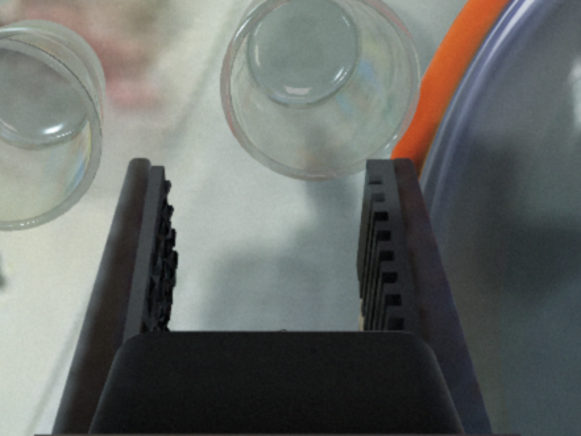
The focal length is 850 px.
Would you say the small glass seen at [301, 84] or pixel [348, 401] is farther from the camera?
The small glass seen at [301, 84]

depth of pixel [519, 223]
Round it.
About 11 inches

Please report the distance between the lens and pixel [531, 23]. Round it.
About 10 inches

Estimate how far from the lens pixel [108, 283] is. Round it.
About 4 inches

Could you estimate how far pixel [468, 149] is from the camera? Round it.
About 11 inches

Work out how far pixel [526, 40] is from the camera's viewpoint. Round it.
About 10 inches

